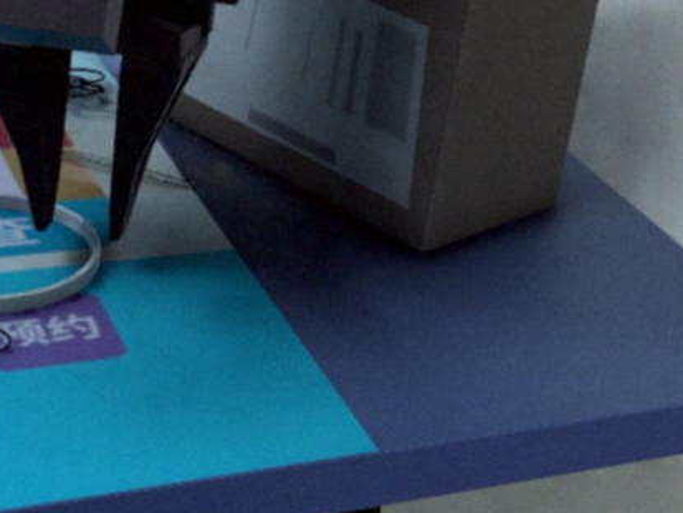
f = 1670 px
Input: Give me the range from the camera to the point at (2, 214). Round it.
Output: 64 cm
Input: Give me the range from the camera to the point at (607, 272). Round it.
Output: 65 cm
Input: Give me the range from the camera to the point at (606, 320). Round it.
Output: 62 cm
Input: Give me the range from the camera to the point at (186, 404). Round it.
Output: 54 cm
